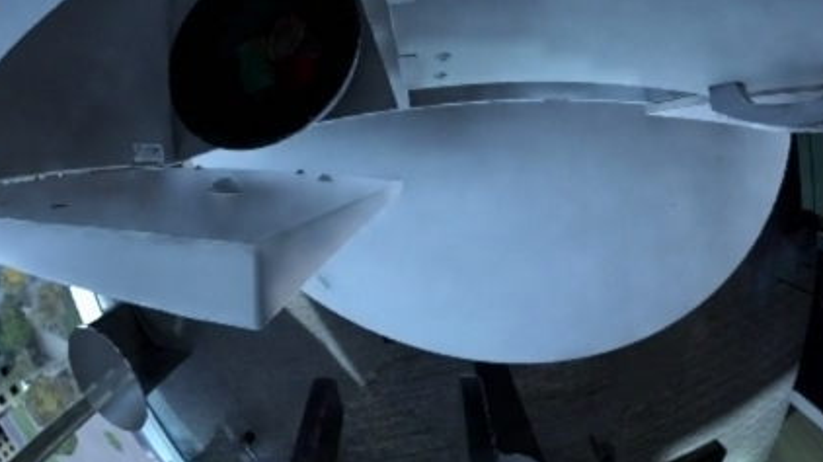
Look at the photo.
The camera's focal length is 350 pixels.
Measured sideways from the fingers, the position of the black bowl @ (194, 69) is 19.4 centimetres left.
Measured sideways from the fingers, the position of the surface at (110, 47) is 26.0 centimetres left.
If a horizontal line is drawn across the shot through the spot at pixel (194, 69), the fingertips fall below it.
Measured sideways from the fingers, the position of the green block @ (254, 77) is 13.3 centimetres left.
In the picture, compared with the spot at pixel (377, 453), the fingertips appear higher.
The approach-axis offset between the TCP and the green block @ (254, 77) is 23.1 centimetres.
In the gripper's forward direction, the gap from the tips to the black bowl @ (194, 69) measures 22.9 centimetres.
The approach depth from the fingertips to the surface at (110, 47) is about 18.7 centimetres.
